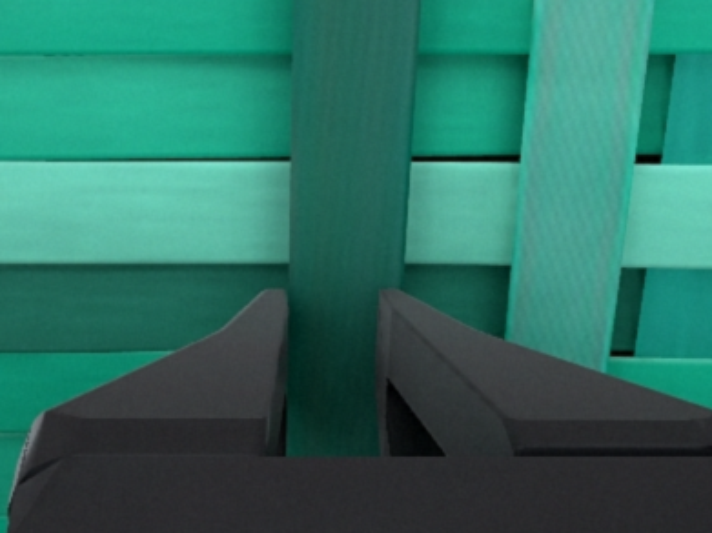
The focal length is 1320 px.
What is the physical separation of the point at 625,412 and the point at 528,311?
0.085 m

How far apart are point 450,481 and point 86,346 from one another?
0.112 metres

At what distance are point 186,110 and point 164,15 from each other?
14 mm

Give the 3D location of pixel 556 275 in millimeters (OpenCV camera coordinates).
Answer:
(29, 1, 193)

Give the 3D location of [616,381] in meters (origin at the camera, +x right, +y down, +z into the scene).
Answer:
(0.024, 0.010, 0.122)

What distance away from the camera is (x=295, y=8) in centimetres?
15.9

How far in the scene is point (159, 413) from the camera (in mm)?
107

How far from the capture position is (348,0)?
159 mm

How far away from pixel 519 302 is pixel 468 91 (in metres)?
0.032

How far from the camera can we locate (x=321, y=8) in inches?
6.28

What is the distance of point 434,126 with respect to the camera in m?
0.187

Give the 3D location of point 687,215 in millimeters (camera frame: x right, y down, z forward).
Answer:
(47, -7, 190)

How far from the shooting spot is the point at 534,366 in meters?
0.128

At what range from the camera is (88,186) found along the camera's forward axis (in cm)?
18.9

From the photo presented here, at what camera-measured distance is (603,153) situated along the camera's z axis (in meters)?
0.184

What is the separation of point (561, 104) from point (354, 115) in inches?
1.23

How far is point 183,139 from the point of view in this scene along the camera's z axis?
18.7 centimetres
